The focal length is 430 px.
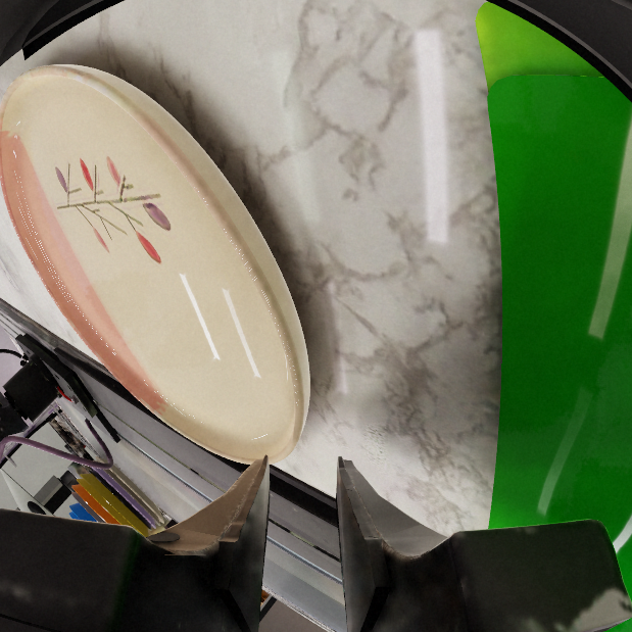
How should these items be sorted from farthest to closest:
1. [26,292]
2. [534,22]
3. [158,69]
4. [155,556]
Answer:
[26,292] → [158,69] → [155,556] → [534,22]

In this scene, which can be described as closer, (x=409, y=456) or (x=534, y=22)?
(x=534, y=22)

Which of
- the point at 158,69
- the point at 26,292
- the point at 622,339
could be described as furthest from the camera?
the point at 26,292

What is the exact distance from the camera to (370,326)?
0.12 metres

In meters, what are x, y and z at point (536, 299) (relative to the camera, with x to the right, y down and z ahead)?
(0.044, -0.005, 0.079)

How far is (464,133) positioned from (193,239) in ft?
0.29

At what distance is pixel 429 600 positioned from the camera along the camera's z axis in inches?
1.62

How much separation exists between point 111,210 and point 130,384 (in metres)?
0.15

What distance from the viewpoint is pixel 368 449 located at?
16.3 cm

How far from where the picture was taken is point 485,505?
0.14m

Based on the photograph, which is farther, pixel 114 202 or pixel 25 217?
pixel 25 217

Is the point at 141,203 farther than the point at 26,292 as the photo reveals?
No

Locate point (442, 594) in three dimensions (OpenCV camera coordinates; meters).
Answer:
(0.014, 0.029, 0.037)

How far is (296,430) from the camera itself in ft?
0.49

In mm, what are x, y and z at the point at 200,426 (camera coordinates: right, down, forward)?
(-69, 64, 241)

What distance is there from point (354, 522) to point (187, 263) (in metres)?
0.10

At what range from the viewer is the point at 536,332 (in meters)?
0.08

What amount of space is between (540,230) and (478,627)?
67mm

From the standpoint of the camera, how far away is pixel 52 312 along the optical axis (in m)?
0.34

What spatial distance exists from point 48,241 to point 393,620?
0.832 ft

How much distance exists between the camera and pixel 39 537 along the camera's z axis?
0.116ft

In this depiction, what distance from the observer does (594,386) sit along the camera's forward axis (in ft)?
0.26
